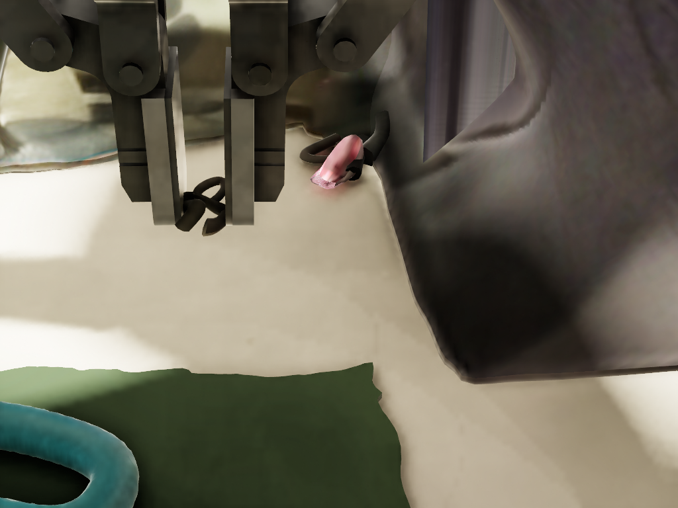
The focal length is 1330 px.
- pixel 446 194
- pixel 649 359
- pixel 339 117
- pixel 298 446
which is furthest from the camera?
pixel 339 117

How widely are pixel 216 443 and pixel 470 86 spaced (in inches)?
5.48

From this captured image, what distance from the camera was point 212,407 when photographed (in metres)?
0.317

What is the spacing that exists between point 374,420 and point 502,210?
0.260 ft

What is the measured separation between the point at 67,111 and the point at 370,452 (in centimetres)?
16.1

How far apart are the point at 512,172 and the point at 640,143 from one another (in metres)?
0.040

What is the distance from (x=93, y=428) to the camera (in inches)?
11.63

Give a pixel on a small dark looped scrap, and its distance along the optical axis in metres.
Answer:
[191,217], 0.308 metres

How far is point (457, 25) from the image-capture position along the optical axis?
370 mm

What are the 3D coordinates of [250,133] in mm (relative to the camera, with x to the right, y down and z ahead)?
(-20, -27, 294)

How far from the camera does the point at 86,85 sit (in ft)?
1.361

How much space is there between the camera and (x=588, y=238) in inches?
13.65

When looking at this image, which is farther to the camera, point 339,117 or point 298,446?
point 339,117

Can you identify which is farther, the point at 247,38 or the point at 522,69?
the point at 522,69

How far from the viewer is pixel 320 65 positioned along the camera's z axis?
0.289m

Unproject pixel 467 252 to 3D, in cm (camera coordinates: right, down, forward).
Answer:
(3.5, 0.0, 35.7)

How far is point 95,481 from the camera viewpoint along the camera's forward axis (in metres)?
0.284

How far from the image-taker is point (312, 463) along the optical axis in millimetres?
304
